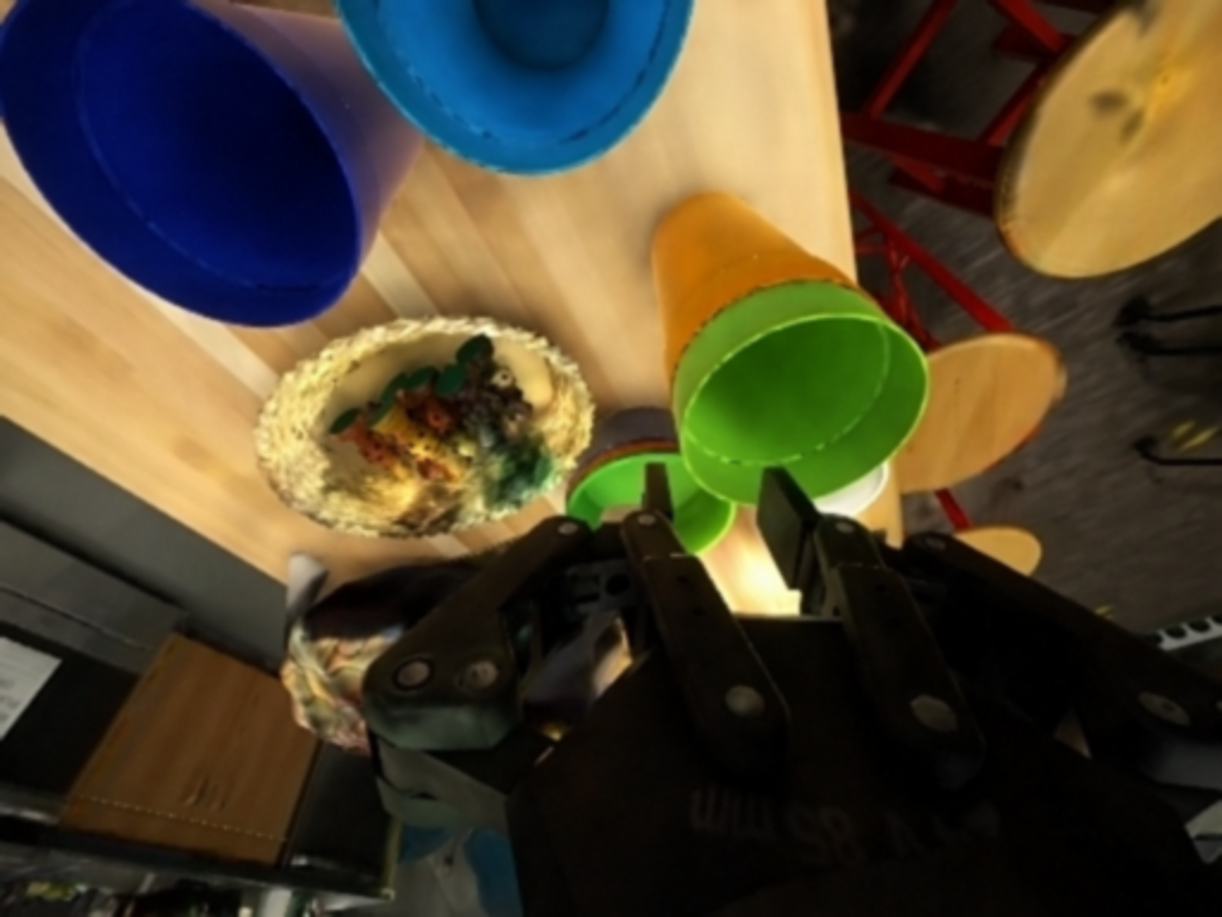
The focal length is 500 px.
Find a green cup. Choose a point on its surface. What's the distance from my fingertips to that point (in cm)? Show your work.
Where the fingertips would meet: at (711, 490), depth ≈ 16.6 cm
Green cup: at (836, 402), depth ≈ 22.3 cm
Forward = object depth - fingertip depth = 22.3 - 16.6 = 5.7 cm
Right of the fingertips ≈ 6.7 cm
Down from the fingertips ≈ -3.5 cm
Total distance = sqrt(forward^2 + right^2 + down^2) = sqrt(5.7^2 + 6.7^2 + (-3.5)^2) = 9.5 cm
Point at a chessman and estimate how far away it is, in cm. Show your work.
Location: (473, 347)
Edges: (465, 343), (534, 409)
Apparent size = sqrt((534 - 465)^2 + (409 - 343)^2) = 95 px
Actual size ≈ 6.8 cm
Distance from the camera = focal length * actual size / apparent size = 500 * 6.8 / 95 = 35.8 cm
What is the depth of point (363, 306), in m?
0.325
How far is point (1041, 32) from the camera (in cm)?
82.0
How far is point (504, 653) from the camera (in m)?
0.079
